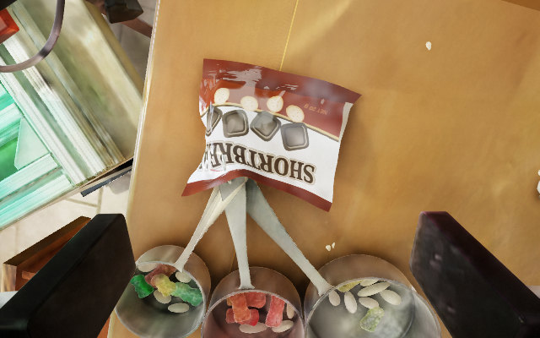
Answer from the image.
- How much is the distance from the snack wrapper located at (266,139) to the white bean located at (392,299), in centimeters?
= 15.0
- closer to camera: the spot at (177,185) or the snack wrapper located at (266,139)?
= snack wrapper located at (266,139)
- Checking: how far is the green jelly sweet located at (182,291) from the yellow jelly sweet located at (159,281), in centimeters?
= 1.9
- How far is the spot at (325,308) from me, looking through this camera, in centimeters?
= 22.2
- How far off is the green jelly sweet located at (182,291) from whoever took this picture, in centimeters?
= 21.4
